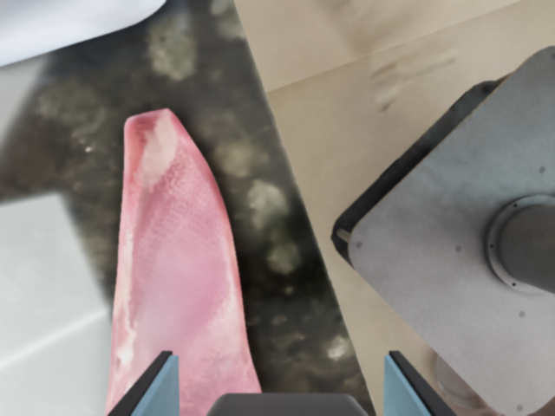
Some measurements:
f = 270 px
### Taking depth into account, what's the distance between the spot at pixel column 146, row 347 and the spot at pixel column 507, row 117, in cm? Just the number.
68

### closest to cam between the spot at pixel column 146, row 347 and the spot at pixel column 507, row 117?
spot at pixel column 146, row 347

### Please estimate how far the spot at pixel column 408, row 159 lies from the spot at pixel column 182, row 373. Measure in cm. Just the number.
69

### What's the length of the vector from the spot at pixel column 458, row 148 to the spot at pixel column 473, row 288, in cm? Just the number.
28

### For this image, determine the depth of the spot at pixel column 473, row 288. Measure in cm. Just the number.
53

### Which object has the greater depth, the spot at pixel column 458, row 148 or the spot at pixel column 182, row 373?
spot at pixel column 458, row 148

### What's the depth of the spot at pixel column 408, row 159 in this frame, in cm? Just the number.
67

